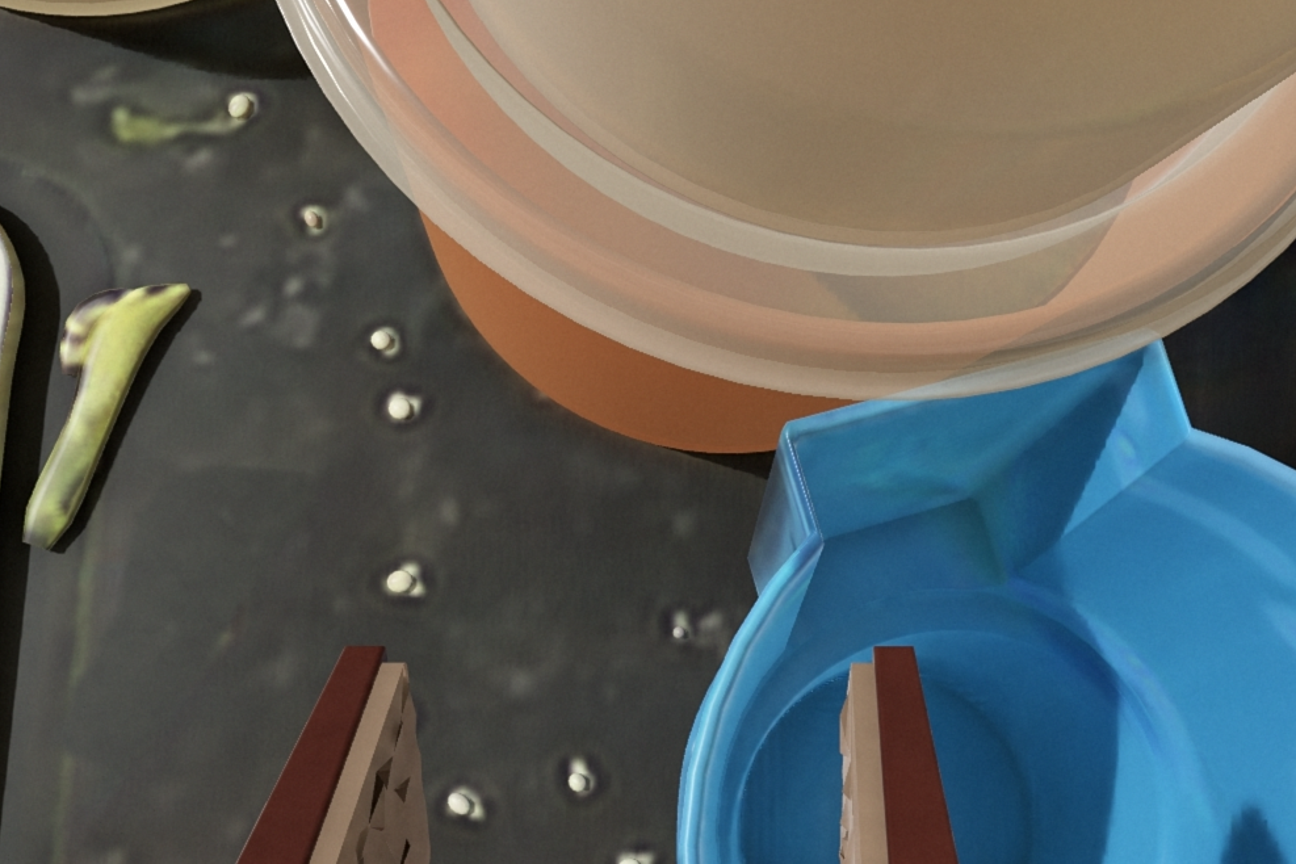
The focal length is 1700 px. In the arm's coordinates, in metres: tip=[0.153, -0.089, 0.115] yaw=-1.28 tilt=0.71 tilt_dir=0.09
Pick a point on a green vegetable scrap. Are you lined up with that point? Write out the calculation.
Green vegetable scrap: at (109, 364)
Going straight down, the gripper lands at: (564, 766)
Error right in the image ≈ -0.076 m
Error up in the image ≈ 0.063 m
Image right, in the arm's axes = (cos(yaw), sin(yaw)) = (cos(-1.28), sin(-1.28)) = (0.287, -0.958)
Image up, in the arm's axes = (-sin(yaw), cos(yaw)) = (0.958, 0.287)
Move = error right × image right + error up × image up = -0.076 × (0.287, -0.958) + 0.063 × (0.958, 0.287) = (0.039, 0.091) m
New position = tip + move = (0.153, -0.089) + (0.039, 0.091) = (0.192, 0.002) m
Length of the move = √(0.039² + 0.091²) = 0.099 m
Lined up (within 0.02 m)? 0.099 ≥ 0.02, so no
